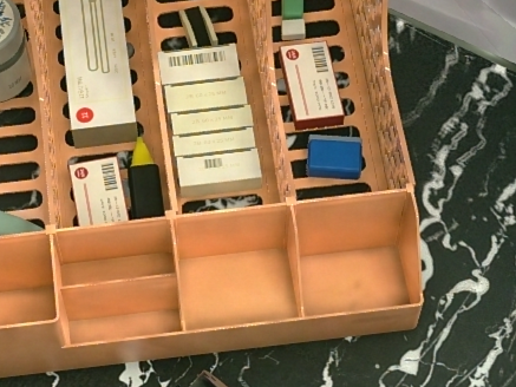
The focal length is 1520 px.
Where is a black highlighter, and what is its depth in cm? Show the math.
Position in the image: (142, 207)
Endpoints: (127, 179), (160, 175)
Span in pixels = sqrt((160 - 127)^2 + (179 - 175)^2) = 33 px
Physical span ≈ 2.4 cm
Depth = focal length * physical span / span in pixels = 1520 * 2.4 / 33 = 110.5 cm
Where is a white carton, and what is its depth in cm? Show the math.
Position in the image: (84, 60)
Endpoints: (63, 54), (127, 47)
Span in pixels = sqrt((127 - 63)^2 + (54 - 47)^2) = 64 px
Physical span ≈ 4.8 cm
Depth = focal length * physical span / span in pixels = 1520 * 4.8 / 64 = 114.0 cm
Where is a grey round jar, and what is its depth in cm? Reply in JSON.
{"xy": [1, 89], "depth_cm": 113.8}
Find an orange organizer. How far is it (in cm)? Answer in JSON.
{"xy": [354, 270], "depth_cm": 108.4}
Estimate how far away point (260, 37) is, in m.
1.107
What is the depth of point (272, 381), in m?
1.050
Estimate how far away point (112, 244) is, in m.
1.038
